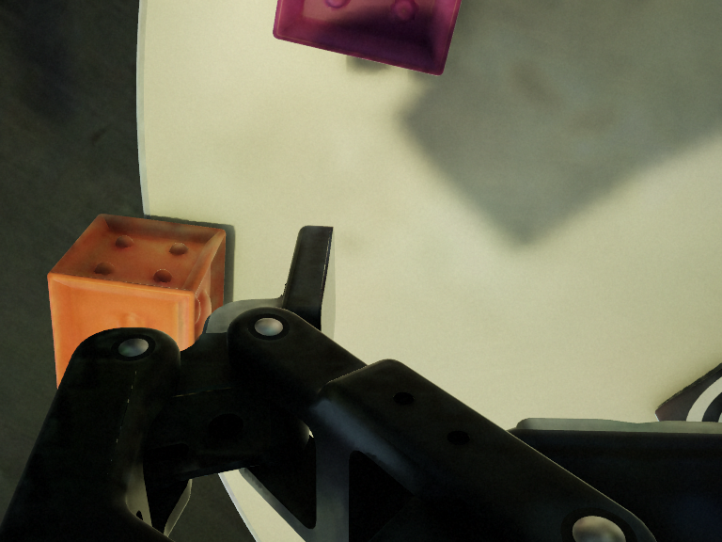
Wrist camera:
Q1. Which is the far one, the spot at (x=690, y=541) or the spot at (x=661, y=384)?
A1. The spot at (x=661, y=384)

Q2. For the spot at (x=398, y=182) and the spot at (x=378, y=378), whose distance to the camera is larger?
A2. The spot at (x=398, y=182)

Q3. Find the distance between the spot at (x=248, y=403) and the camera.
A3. 11.4 centimetres

